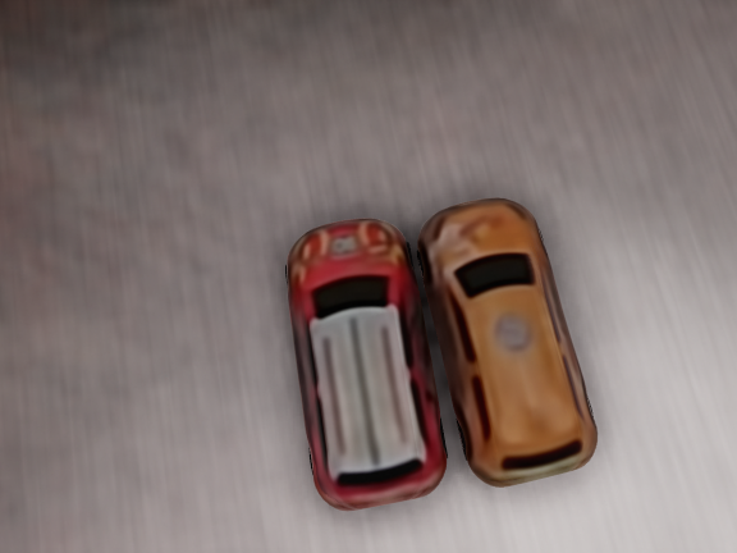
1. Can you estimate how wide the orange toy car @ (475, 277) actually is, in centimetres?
Approximately 2.8 centimetres.
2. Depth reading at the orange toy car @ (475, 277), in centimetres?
The depth is 16.0 centimetres.
